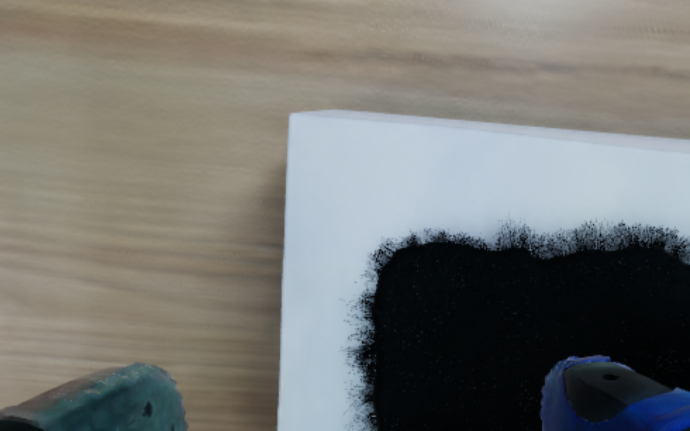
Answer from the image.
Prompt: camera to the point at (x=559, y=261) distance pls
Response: 157 mm

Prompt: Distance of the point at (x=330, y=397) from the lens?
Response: 169 mm

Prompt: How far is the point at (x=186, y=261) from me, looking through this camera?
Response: 249 mm

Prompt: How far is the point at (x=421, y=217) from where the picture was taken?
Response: 162 mm

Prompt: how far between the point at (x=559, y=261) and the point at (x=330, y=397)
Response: 58 mm

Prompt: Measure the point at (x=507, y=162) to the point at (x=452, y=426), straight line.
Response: 57 mm

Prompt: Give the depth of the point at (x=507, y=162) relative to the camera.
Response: 160 mm

